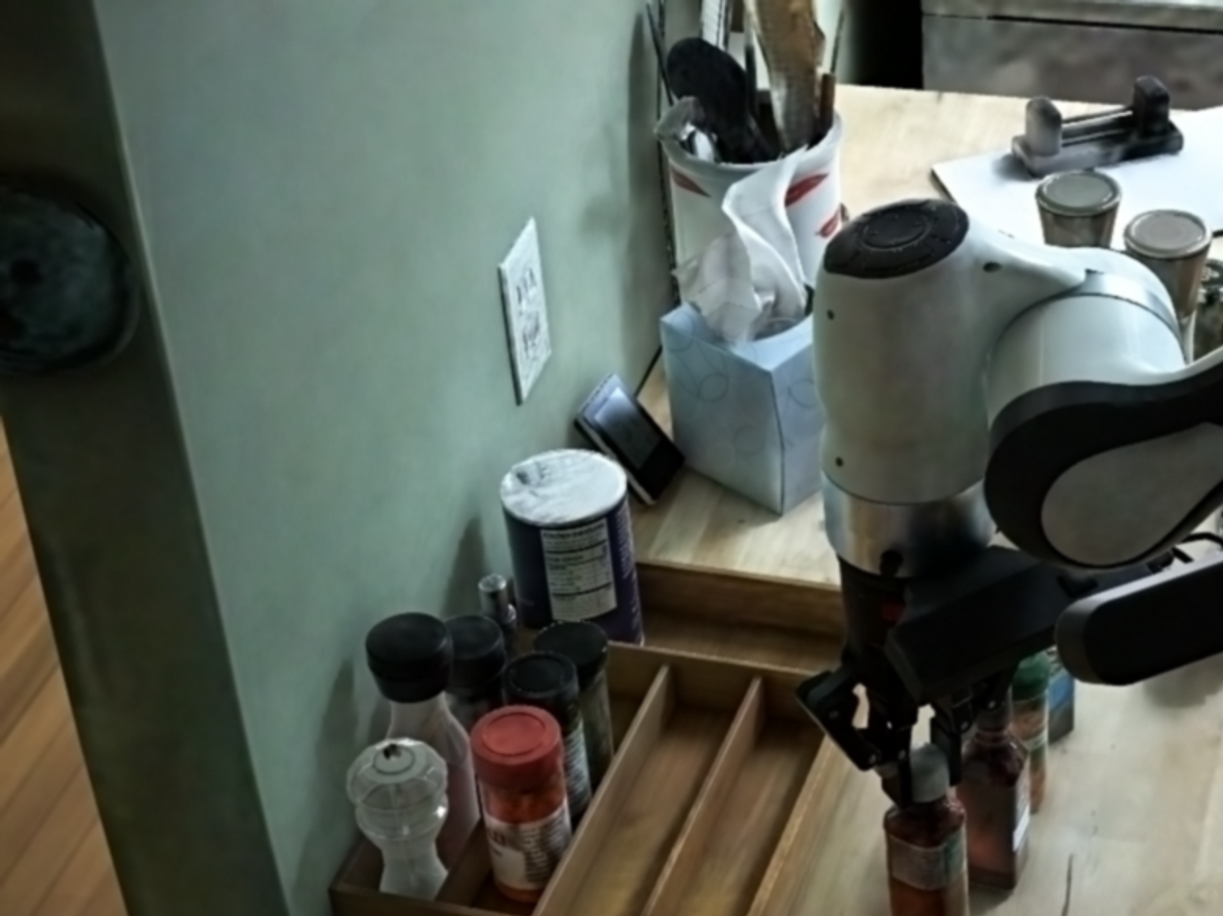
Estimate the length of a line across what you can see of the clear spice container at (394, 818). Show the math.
True size ≈ 5.3 cm
Opposite edges: (357, 818), (446, 818)
Size in pixels = 446 - 357 = 89 px
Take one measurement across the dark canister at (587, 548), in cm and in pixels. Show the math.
True size ≈ 8.2 cm
Opposite edges: (510, 557), (632, 543)
Size in pixels = sqrt((632 - 510)^2 + (557 - 543)^2) = 123 px
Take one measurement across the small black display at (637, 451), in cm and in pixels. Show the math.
True size ≈ 9.0 cm
Opposite edges: (590, 395), (667, 486)
Size in pixels = sqrt((667 - 590)^2 + (486 - 395)^2) = 119 px
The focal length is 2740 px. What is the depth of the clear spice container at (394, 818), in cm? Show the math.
Depth = focal length * true size / size in pixels = 2740 * 5.3 / 89 = 163.2 cm
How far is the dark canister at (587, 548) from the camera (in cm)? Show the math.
Depth = focal length * true size / size in pixels = 2740 * 8.2 / 123 = 182.7 cm
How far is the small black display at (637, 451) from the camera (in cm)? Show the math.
Depth = focal length * true size / size in pixels = 2740 * 9.0 / 119 = 207.2 cm
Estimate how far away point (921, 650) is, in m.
1.313
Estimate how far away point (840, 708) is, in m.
1.414
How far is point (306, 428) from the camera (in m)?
1.561
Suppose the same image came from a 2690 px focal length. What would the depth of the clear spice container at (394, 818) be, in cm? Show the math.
Depth = focal length * true size / size in pixels = 2690 * 5.3 / 89 = 160.2 cm
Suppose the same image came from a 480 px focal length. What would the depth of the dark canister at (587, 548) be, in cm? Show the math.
Depth = focal length * true size / size in pixels = 480 * 8.2 / 123 = 32.0 cm
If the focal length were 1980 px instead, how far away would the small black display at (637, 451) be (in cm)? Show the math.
Depth = focal length * true size / size in pixels = 1980 * 9.0 / 119 = 149.7 cm
